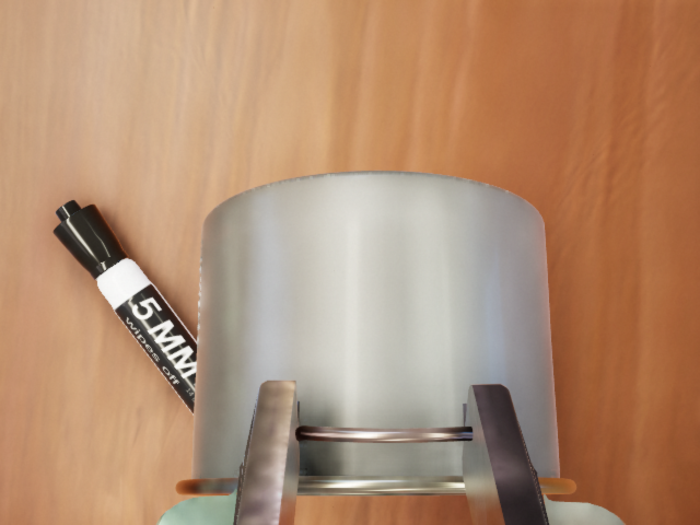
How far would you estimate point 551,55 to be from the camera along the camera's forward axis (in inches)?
12.30

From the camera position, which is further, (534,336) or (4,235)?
(4,235)

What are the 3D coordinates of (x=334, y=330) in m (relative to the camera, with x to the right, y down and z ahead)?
(-0.003, 0.014, 0.172)

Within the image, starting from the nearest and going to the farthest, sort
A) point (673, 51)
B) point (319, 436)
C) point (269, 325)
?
1. point (319, 436)
2. point (269, 325)
3. point (673, 51)

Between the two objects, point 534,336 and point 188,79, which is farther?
point 188,79

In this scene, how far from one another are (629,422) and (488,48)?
0.15 meters

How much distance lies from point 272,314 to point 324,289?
13 mm

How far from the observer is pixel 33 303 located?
1.053 ft

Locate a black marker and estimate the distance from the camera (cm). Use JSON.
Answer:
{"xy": [179, 353], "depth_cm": 30.5}

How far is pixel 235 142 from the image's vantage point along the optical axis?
31.6 centimetres

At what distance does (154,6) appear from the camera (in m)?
0.31

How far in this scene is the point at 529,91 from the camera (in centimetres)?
31.3

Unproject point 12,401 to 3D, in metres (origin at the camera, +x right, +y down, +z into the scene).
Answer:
(-0.132, 0.054, 0.324)

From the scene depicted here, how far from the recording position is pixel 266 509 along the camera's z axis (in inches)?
4.77

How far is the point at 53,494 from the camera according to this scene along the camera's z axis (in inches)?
12.88

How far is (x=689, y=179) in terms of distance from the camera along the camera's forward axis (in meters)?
0.32

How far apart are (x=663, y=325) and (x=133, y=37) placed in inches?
9.05

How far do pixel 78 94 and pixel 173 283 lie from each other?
0.263 ft
